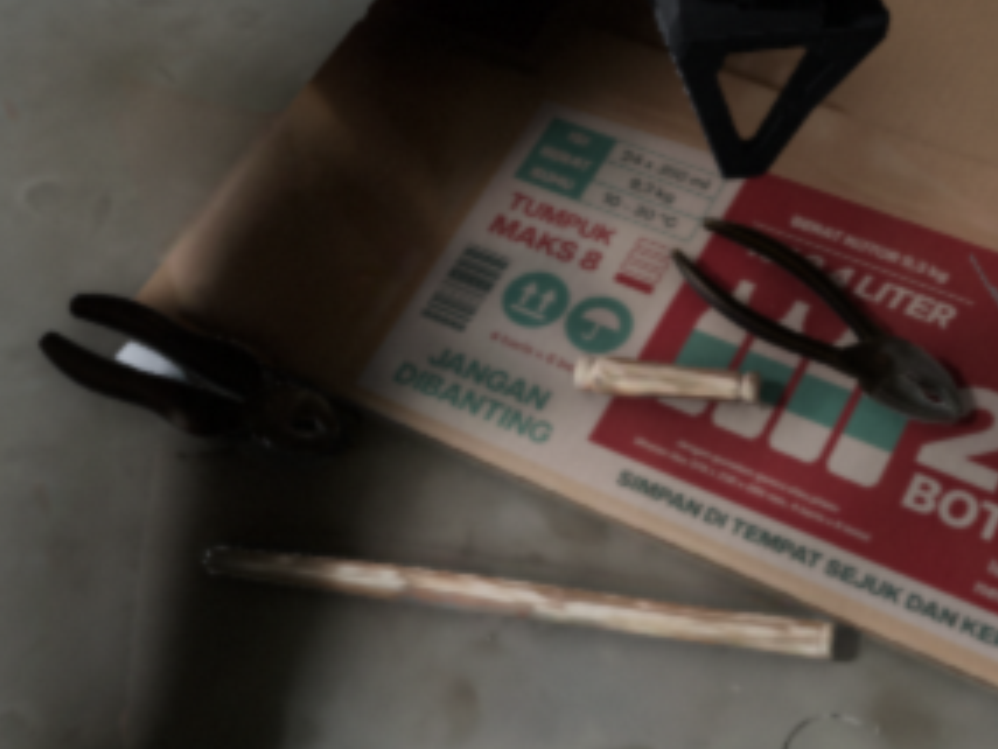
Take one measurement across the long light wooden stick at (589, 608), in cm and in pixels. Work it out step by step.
Actual size ~ 26.8 cm
Edge pixels: (206, 559), (832, 640)
Size in pixels = sqrt((832 - 206)**2 + (640 - 559)**2) = 631 px
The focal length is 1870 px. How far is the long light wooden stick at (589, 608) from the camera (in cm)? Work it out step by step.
Depth = focal length * actual size / size in pixels = 1870 * 26.8 / 631 = 79.4 cm
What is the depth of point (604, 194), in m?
0.913
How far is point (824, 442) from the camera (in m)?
0.817
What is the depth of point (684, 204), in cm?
90.5
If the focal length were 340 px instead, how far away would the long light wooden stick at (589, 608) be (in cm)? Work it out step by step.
Depth = focal length * actual size / size in pixels = 340 * 26.8 / 631 = 14.4 cm
